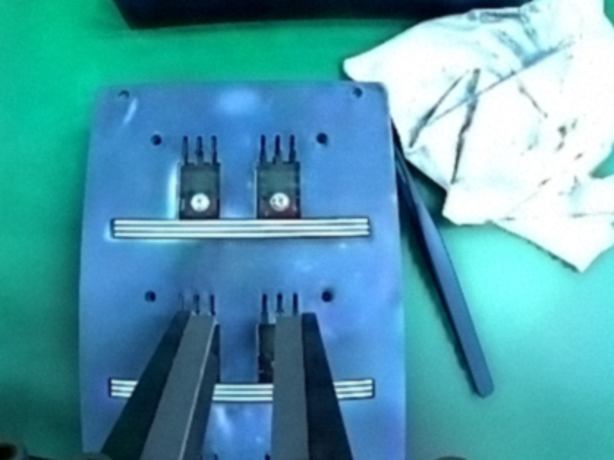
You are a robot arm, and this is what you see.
What does the arm have to do, in the gripper's frame, to bring its fingertips to the white cloth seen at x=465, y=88?
right 103 mm; up 71 mm; forward 110 mm
Forward gap along the gripper's axis between gripper tips and the black tweezers?
75 mm
How far apart are the fingertips and the rectangular plate seen at x=211, y=115?
87 mm
to get to the surface at x=208, y=284, which way does the gripper go and how far on each axis
left 15 mm; up 6 mm; forward 28 mm
